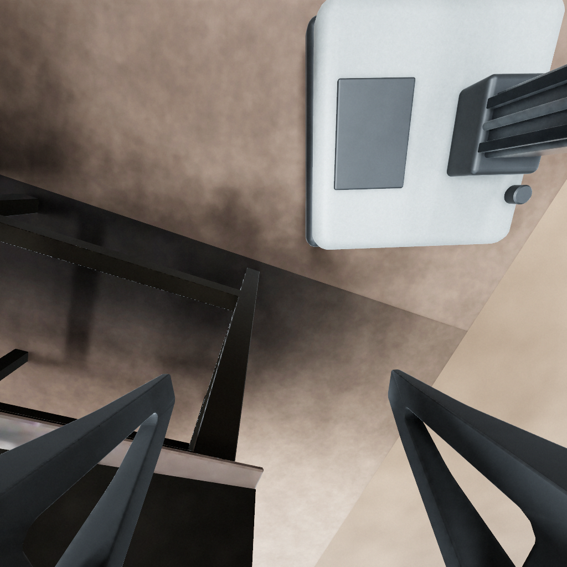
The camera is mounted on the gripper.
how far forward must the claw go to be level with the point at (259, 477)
1.9 inches
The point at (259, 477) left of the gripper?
Yes
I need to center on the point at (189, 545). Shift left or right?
Left
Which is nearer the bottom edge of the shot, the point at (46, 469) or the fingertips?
The point at (46, 469)
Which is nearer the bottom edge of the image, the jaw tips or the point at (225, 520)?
The point at (225, 520)
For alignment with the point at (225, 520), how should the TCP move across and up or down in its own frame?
1.5 inches to the left, then 5.3 inches down
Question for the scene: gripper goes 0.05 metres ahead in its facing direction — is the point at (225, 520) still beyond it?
No
